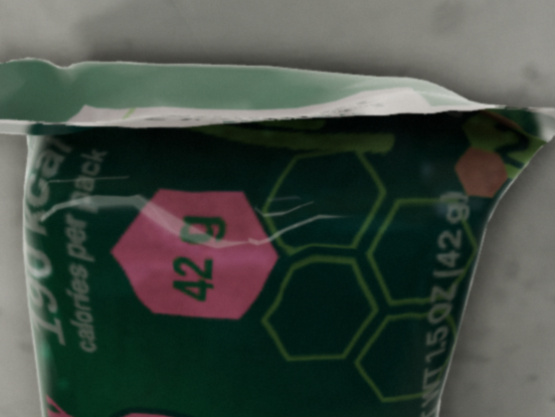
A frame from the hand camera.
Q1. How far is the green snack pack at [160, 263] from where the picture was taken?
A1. About 0.075 metres.

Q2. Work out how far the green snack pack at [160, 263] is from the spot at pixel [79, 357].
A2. About 0.014 metres.

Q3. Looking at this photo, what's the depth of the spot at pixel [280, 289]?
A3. About 0.076 metres.

